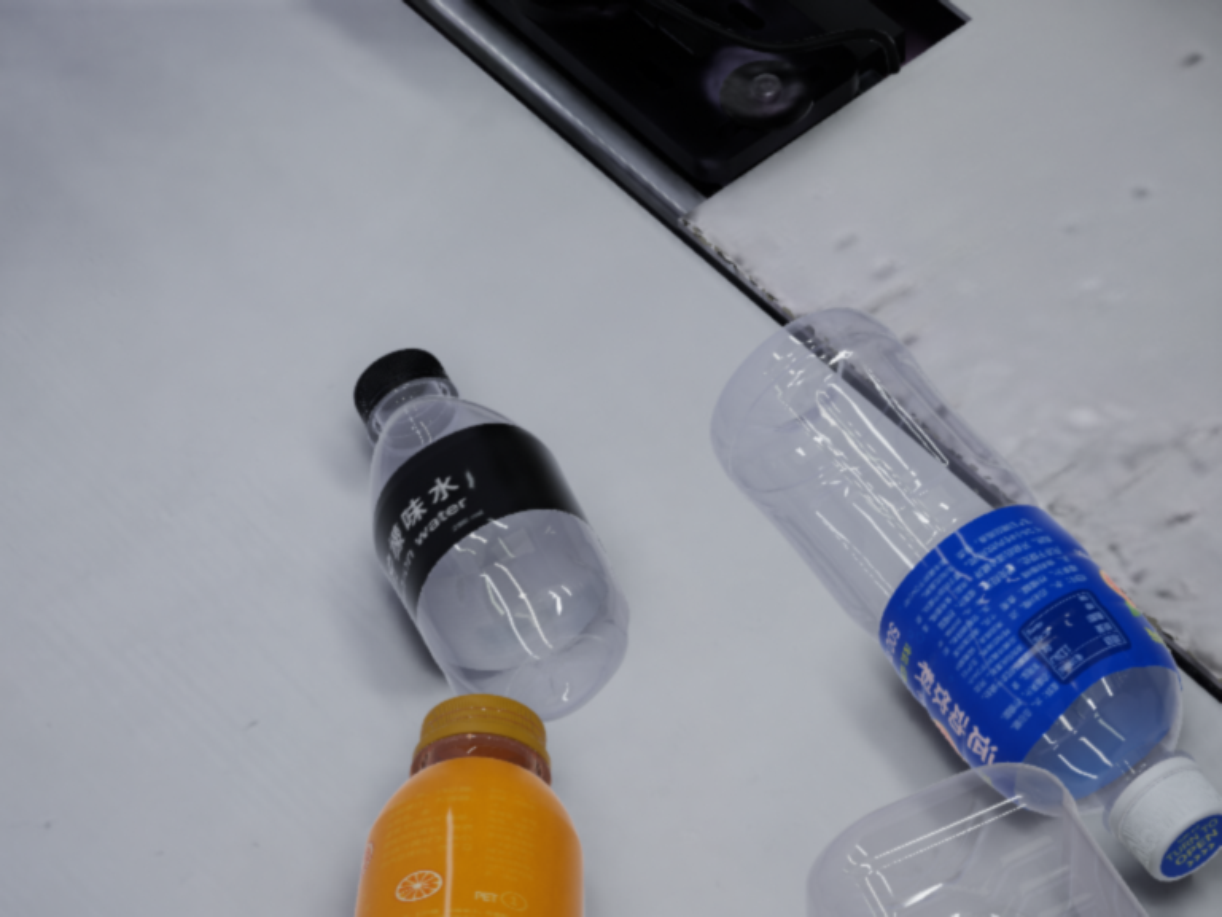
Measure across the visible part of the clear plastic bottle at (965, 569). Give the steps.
Actual size ≈ 6.3 cm
Edge pixels: (880, 645), (1038, 506)
Size in the image = √((1038 - 880)² + (645 - 506)²) = 210 px
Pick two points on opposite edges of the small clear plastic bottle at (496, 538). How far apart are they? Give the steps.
Actual size ≈ 6.1 cm
Edge pixels: (397, 592), (575, 497)
Size in the image = √((575 - 397)² + (592 - 497)²) = 202 px
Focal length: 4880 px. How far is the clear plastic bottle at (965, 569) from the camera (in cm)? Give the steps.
Depth = focal length · actual size / size in the image = 4880 · 6.3 / 210 = 146.4 cm
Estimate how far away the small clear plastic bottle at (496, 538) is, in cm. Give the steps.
Depth = focal length · actual size / size in the image = 4880 · 6.1 / 202 = 147.4 cm
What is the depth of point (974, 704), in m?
1.414
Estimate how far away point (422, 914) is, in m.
1.361
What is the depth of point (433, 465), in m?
1.462
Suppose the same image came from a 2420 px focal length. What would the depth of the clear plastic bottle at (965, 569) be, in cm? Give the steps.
Depth = focal length · actual size / size in the image = 2420 · 6.3 / 210 = 72.6 cm
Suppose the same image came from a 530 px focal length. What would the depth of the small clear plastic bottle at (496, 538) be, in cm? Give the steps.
Depth = focal length · actual size / size in the image = 530 · 6.1 / 202 = 16.0 cm
